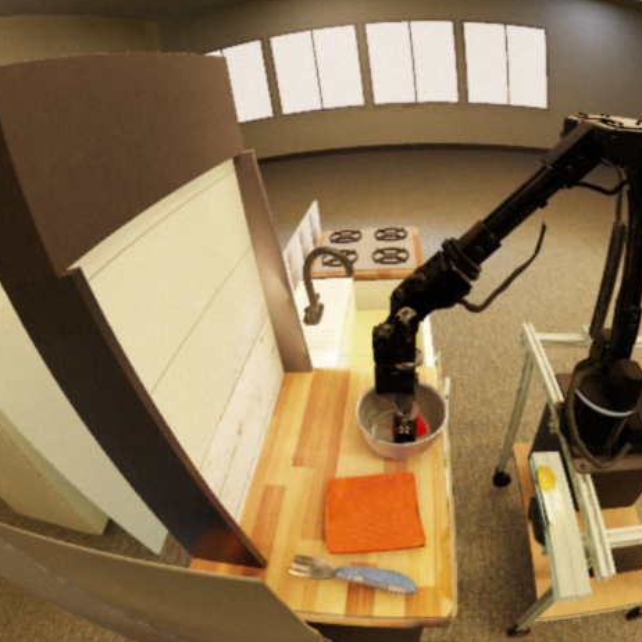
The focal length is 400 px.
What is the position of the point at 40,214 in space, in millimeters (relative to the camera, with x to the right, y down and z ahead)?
(-149, -64, 178)

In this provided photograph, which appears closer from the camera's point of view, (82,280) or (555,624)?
(82,280)

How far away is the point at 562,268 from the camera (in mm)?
1940

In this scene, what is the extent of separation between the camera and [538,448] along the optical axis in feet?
2.411

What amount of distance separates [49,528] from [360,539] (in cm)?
121.3

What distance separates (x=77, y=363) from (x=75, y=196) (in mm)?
105

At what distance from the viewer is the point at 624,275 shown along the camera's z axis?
0.327 m

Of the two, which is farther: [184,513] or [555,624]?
[555,624]

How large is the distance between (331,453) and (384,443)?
0.282 ft

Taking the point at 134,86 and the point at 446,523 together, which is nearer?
the point at 134,86

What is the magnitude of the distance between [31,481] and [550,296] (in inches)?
83.94

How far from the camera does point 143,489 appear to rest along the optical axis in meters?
0.307

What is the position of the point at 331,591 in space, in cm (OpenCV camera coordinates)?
(0.9, 26.8, 33.8)

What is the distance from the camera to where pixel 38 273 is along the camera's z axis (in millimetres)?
192

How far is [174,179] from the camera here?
0.316 m

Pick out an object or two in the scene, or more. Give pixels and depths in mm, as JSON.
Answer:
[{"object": "orange cloth", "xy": [364, 530], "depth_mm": 386}, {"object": "fork", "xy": [398, 581], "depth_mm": 323}]

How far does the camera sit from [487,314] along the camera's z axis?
1.639 metres

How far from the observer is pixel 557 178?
0.972 feet
